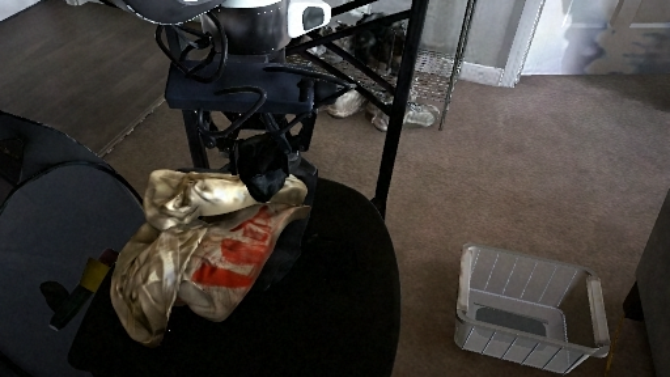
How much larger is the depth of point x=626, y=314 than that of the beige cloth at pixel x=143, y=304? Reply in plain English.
by 0.63 m
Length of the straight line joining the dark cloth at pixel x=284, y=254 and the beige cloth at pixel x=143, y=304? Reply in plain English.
Roughly 0.20 m in a straight line.
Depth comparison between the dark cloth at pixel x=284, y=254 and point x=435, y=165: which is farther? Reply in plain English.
Farther: point x=435, y=165
